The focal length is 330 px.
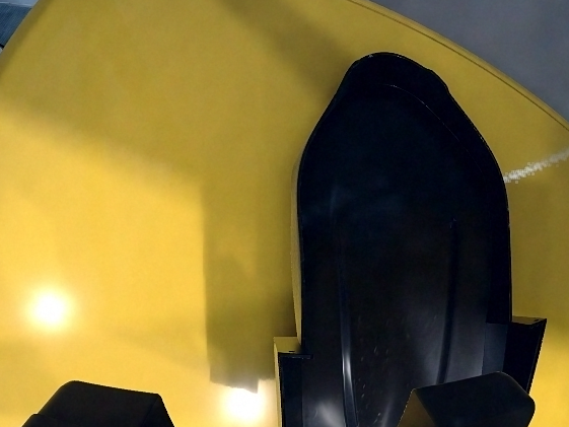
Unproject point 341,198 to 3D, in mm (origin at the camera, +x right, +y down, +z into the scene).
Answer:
(32, -9, 184)

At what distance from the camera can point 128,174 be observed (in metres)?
0.186

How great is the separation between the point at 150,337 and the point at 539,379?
28.4 cm

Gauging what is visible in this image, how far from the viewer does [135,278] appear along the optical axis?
0.177 metres

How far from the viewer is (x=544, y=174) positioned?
209 mm

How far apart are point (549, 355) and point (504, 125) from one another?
18.7cm

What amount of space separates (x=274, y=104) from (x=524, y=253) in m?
0.206

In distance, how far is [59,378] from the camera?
0.532 feet

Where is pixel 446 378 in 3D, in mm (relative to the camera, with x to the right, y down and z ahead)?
(100, 102, 171)

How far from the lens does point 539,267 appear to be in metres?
0.197

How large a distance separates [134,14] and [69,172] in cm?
12.9

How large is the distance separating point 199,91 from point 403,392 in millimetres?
224

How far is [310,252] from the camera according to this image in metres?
0.175

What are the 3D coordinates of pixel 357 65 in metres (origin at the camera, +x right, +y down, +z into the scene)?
(0.043, -0.087, 0.179)

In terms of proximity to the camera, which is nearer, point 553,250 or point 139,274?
point 139,274

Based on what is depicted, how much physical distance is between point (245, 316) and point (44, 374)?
0.481 feet

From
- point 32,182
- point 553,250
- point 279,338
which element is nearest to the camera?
point 279,338

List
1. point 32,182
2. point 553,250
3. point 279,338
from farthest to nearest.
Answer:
point 553,250, point 32,182, point 279,338

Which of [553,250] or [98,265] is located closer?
[98,265]

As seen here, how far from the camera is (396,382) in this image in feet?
0.563

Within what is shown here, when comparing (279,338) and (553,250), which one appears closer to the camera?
(279,338)

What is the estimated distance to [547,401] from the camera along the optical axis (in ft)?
0.598

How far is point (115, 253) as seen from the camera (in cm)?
17.8
